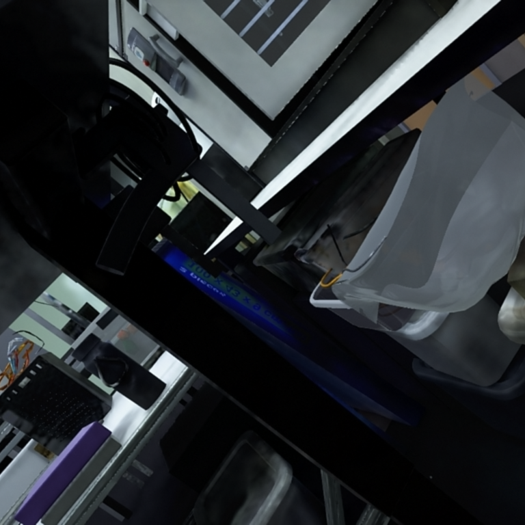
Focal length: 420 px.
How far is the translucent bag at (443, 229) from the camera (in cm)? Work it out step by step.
Physical span ≈ 24.0 cm
Edges: (393, 305), (521, 115)
Span in pixels = √((521 - 393)² + (305 - 115)²) = 229 px
Distance = focal length · physical span / span in pixels = 420 · 24.0 / 229 = 44.0 cm
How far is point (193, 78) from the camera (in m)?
1.15
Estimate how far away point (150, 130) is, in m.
0.38
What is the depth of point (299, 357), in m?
1.37
